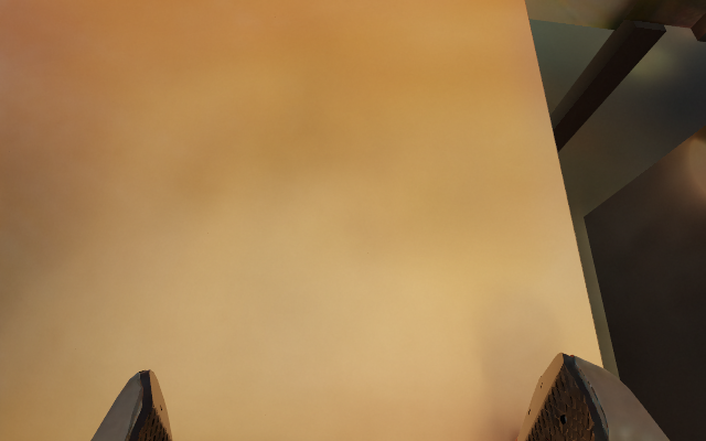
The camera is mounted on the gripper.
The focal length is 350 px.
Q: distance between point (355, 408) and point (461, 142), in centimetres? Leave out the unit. 29.5
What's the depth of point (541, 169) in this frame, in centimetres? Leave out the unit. 39.0
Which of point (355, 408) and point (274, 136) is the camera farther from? point (274, 136)
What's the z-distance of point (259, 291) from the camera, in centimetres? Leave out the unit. 30.7
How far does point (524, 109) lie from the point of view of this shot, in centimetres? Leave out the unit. 43.2
